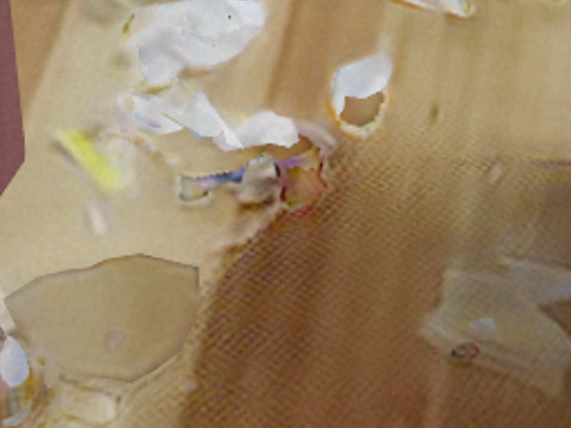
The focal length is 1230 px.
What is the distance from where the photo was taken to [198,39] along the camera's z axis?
28.0cm

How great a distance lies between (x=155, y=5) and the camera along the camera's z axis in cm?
27.9

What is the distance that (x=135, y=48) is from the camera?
0.907ft

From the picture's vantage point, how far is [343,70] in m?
0.283

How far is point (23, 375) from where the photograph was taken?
0.707ft
